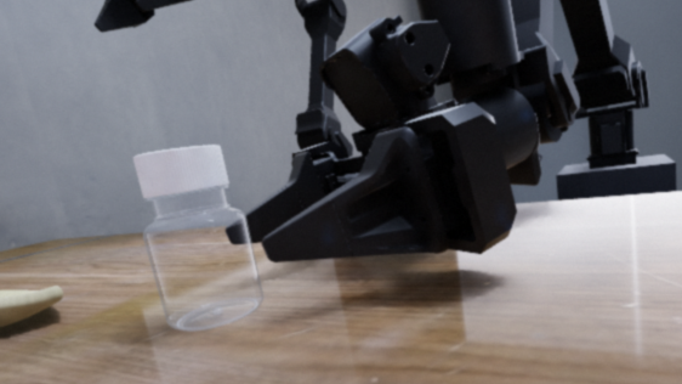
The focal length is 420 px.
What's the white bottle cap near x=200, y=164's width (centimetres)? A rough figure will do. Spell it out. two centimetres
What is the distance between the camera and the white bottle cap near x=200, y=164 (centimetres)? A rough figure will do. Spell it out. eighteen centimetres
